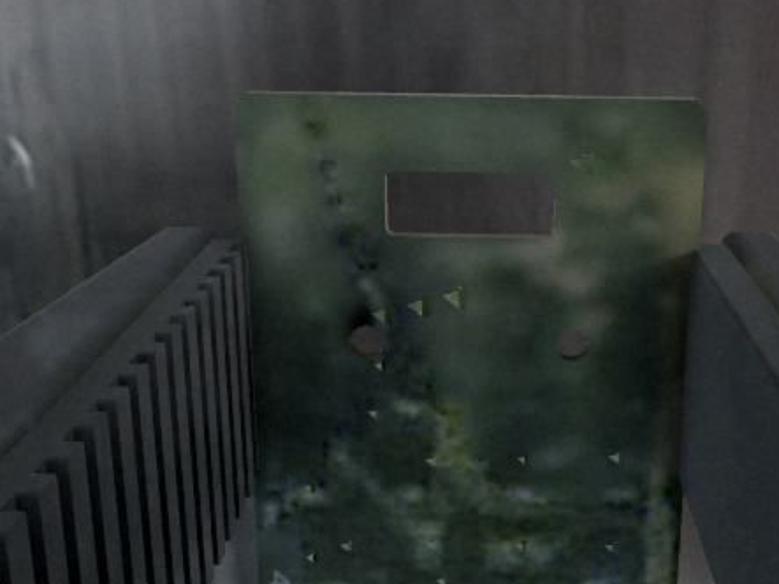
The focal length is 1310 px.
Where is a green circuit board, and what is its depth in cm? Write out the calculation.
Location: (533, 507)
Opposite edges: (258, 463), (680, 463)
Span in the image = 680 − 258 = 422 px
Actual span ≈ 3.6 cm
Distance = focal length × actual span ÷ span in the image = 1310 × 3.6 ÷ 422 = 11.2 cm
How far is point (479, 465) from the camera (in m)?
0.112
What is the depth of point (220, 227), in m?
0.236
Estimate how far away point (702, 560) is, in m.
0.257
